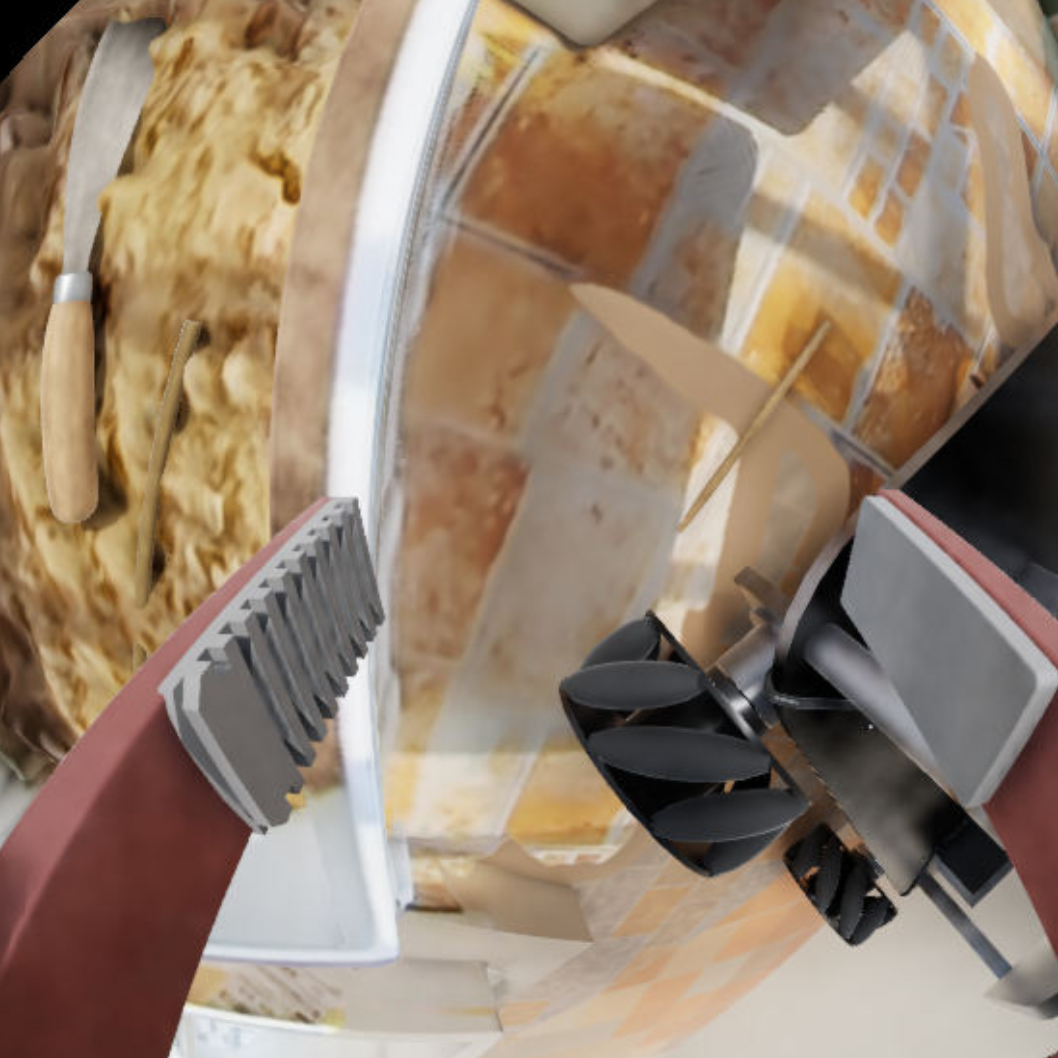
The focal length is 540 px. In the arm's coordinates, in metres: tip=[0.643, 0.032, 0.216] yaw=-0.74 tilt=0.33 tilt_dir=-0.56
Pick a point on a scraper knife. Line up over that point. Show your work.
Scraper knife: pixel (72, 396)
Spot straight below the gripper: (465, 389)
Gap right in the image ≈ -0.146 m
Gap up in the image ≈ 0.036 m
Image right, in the arm's axes = (cos(yaw), sin(yaw)) = (cos(-0.74), sin(-0.74)) = (0.738, -0.674)
Image up, in the arm's axes = (-sin(yaw), cos(yaw)) = (0.674, 0.738)
Move = gap right * image right + gap up * image up = -0.146 * (0.738, -0.674) + 0.036 * (0.674, 0.738) = (-0.083, 0.125) m
Goal = tip + move = (0.643, 0.032) + (-0.083, 0.125) = (0.560, 0.157) m
Length of the move = sqrt((-0.083)^2 + 0.125^2) = 0.150 m
Lined up to begin with (within 0.02 m)? 0.150 >= 0.02, so no
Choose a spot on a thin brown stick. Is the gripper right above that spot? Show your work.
Thin brown stick: pixel (143, 555)
Spot straight below the gripper: (465, 389)
Gap right in the image ≈ -0.137 m
Gap up in the image ≈ -0.026 m
Image right, in the arm's axes = (cos(yaw), sin(yaw)) = (cos(-0.74), sin(-0.74)) = (0.738, -0.674)
Image up, in the arm's axes = (-sin(yaw), cos(yaw)) = (0.674, 0.738)
Move = gap right * image right + gap up * image up = -0.137 * (0.738, -0.674) + (-0.026) * (0.674, 0.738) = (-0.119, 0.073) m
Goal = tip + move = (0.643, 0.032) + (-0.119, 0.073) = (0.524, 0.105) m
Length of the move = sqrt((-0.119)^2 + 0.073^2) = 0.140 m
Lined up (within 0.02 m)? 0.140 >= 0.02, so no
